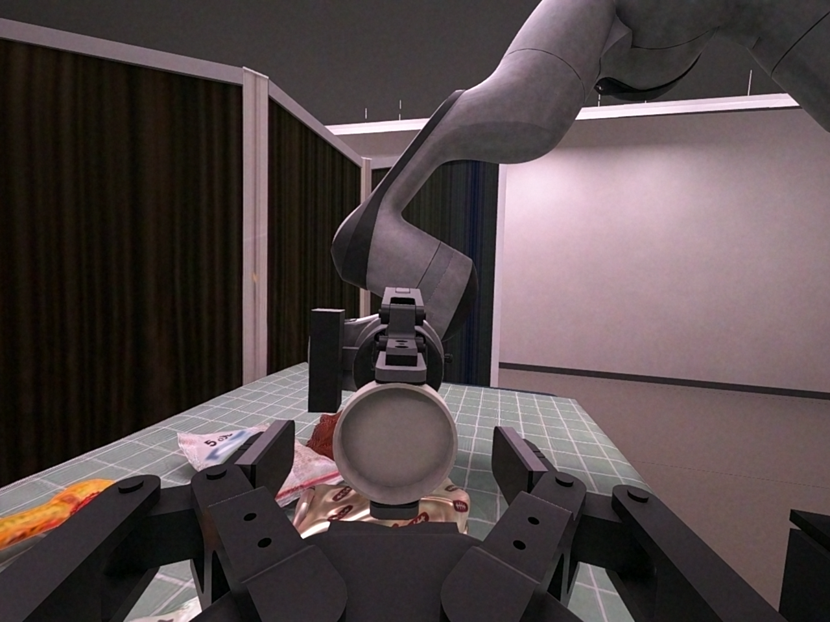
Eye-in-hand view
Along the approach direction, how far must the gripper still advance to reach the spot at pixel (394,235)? Estimated 219 mm.
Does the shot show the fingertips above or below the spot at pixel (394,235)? The fingertips appear below the spot at pixel (394,235) in the shot.
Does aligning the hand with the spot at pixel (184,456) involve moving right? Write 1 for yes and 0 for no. 0
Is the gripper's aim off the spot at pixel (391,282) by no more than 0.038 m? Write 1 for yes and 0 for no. 0
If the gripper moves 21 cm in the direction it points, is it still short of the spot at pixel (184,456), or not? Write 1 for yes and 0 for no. 1
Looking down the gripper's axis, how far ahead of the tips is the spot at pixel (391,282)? Approx. 222 mm.
